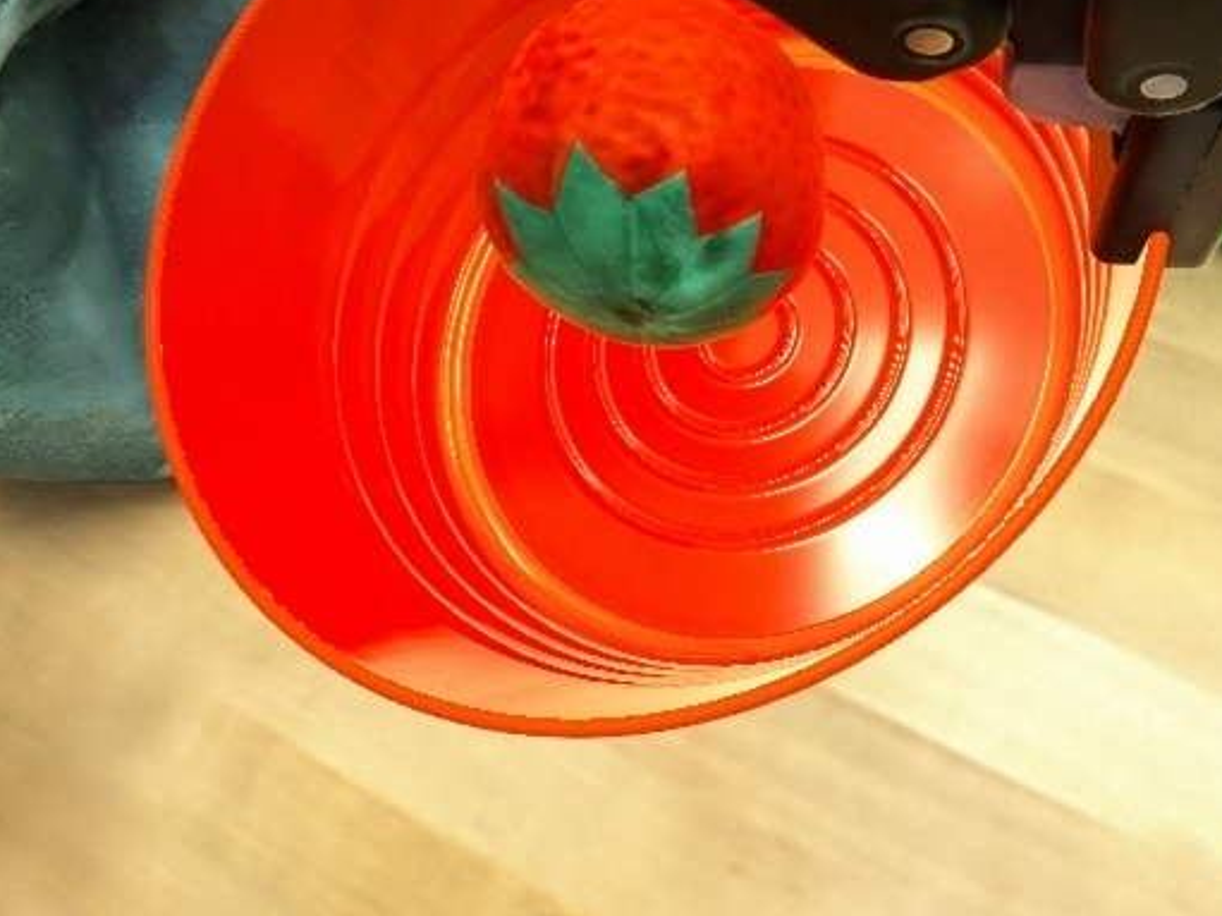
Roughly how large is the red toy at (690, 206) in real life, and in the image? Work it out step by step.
Physical size: about 4.4 cm
Edge pixels: (525, 40), (784, 300)
Size in the image = sqrt((784 - 525)^2 + (300 - 40)^2) = 367 px
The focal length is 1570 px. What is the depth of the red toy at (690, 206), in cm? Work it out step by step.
Distance = focal length * physical size / size in the image = 1570 * 4.4 / 367 = 18.8 cm
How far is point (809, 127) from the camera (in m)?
0.194
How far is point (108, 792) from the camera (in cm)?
29.7
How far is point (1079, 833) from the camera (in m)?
0.248
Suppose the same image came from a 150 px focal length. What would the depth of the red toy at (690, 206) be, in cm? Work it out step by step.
Distance = focal length * physical size / size in the image = 150 * 4.4 / 367 = 1.8 cm
